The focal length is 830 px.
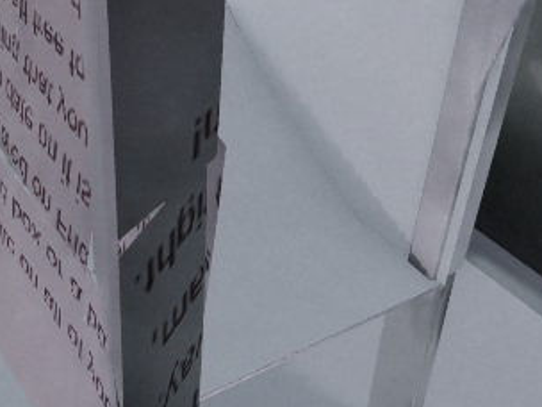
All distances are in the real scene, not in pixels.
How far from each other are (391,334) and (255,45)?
24.3 cm

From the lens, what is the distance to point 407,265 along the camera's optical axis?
0.549 m

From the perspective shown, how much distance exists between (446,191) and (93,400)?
1.104 ft

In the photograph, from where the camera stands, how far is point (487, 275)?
1.864 feet

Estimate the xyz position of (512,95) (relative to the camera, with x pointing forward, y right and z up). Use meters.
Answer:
(0.722, 0.200, 0.091)

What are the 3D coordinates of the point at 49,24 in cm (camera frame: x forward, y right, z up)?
(18.9, -5.2, 4.2)

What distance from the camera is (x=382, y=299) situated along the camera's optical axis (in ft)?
1.718

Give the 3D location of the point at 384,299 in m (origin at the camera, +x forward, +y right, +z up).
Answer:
(0.524, 0.068, -0.058)

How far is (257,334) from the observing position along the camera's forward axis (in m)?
0.492

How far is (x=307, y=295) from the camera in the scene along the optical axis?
520 millimetres

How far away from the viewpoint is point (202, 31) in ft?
0.331

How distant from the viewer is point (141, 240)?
0.101m

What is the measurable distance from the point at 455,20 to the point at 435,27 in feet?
0.048

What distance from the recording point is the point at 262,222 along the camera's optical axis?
55.7cm

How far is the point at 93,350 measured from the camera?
198 millimetres
